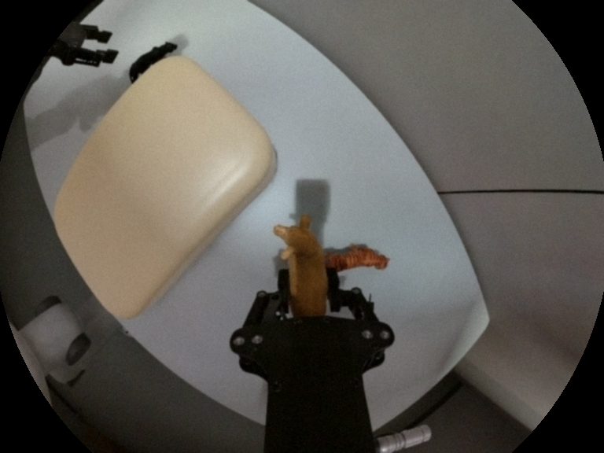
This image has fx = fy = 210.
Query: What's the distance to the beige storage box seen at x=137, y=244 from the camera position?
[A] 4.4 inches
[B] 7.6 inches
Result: [B] 7.6 inches
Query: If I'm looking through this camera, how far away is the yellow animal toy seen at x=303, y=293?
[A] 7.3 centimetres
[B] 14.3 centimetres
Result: [B] 14.3 centimetres
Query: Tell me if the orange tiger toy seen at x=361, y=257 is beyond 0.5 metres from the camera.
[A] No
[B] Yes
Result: [A] No
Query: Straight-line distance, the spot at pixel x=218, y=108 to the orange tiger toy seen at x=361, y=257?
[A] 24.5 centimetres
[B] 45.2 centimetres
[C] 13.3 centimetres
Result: [A] 24.5 centimetres
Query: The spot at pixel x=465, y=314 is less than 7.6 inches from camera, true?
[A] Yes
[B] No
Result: [B] No
